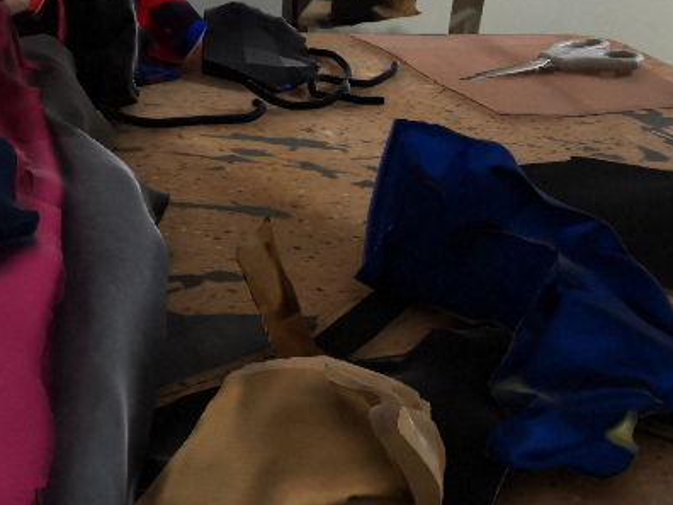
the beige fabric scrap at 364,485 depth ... 246mm
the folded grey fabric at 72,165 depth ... 368mm
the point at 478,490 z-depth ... 309mm
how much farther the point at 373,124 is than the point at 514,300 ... 275mm
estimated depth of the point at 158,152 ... 582mm
